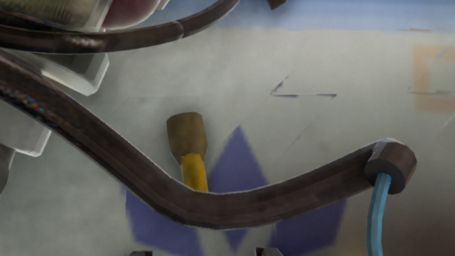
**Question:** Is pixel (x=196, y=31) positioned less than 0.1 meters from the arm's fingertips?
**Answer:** Yep.

